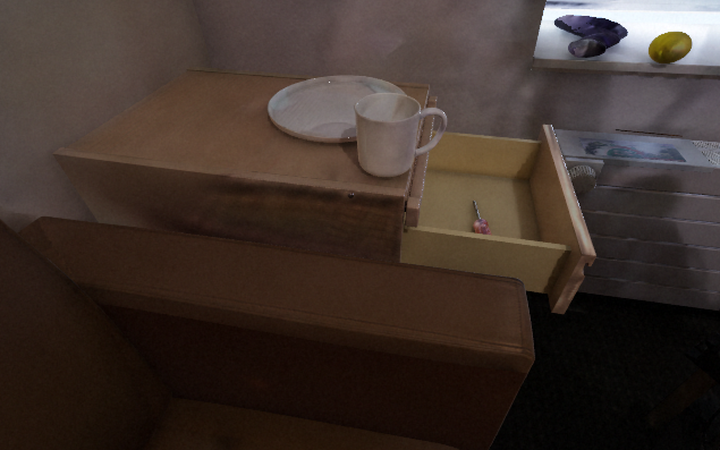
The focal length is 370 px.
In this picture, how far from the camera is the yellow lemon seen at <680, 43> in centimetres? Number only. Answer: 67.7
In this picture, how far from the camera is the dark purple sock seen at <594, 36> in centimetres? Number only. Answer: 80.4
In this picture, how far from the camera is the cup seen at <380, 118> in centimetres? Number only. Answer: 55.6
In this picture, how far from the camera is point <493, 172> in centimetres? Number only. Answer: 84.3
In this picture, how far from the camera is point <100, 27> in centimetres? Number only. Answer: 68.6
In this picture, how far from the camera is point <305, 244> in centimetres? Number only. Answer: 62.1
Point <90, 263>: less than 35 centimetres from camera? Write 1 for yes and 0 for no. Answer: 0
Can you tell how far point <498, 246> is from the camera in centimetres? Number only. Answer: 57.2
